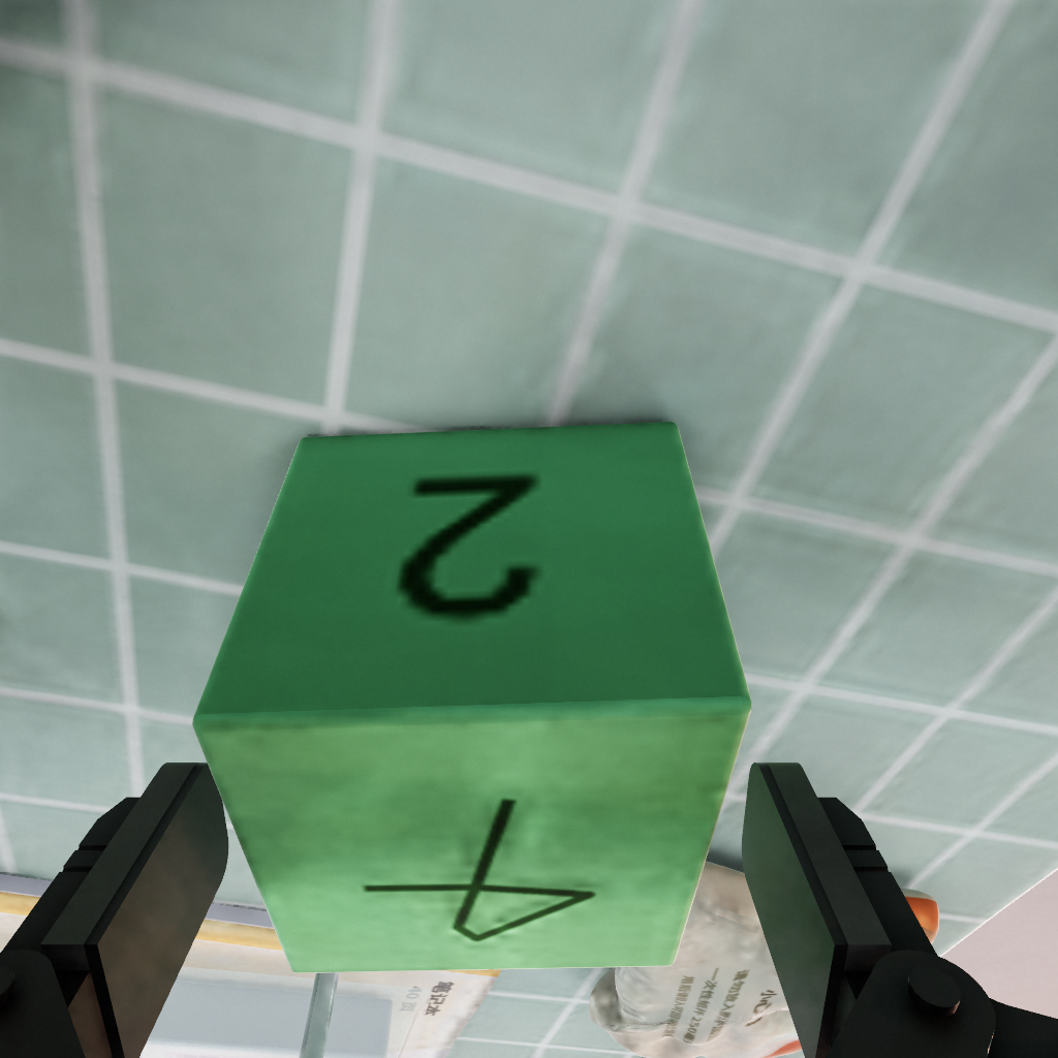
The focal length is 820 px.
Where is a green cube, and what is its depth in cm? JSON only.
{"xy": [486, 623], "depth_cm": 10.8}
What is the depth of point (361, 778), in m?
0.105
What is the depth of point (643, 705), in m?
0.097
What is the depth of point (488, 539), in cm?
12.1
